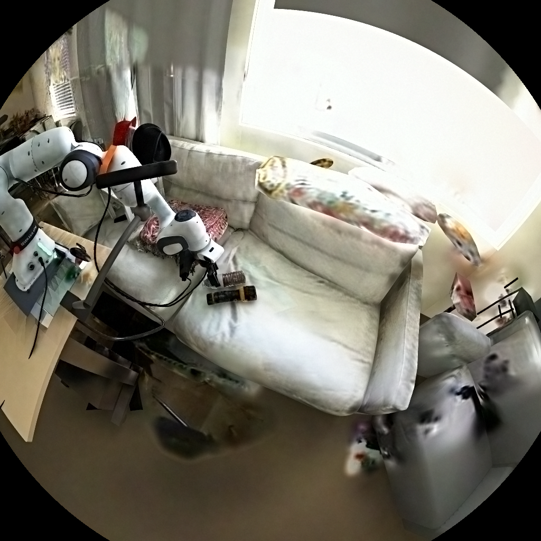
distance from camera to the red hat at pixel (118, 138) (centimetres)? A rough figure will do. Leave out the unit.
79

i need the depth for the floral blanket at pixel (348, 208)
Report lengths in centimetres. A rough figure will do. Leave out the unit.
74

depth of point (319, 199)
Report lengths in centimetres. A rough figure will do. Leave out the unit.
76

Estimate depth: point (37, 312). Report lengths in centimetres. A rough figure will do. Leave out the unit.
37

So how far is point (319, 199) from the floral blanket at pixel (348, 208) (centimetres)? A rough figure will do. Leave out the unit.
11

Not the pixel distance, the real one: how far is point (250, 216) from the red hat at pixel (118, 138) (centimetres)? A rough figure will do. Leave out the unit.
87

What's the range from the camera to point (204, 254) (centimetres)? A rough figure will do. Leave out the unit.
72

